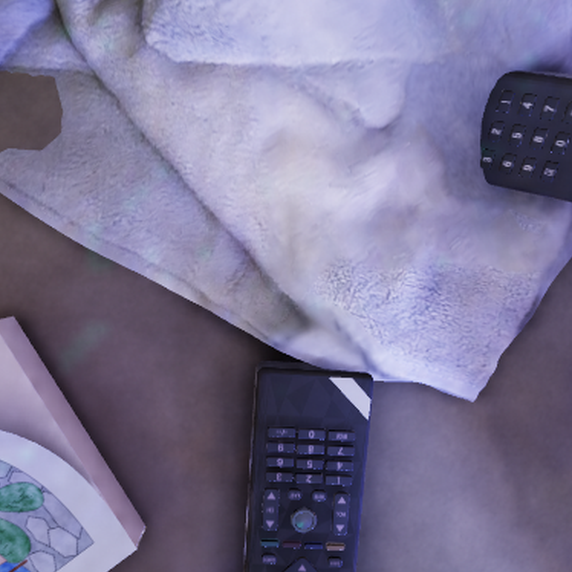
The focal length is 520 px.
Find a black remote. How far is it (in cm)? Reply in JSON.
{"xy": [288, 559], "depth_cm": 25.4}
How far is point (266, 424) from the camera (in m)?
0.245
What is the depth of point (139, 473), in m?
0.265
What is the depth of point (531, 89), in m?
0.226
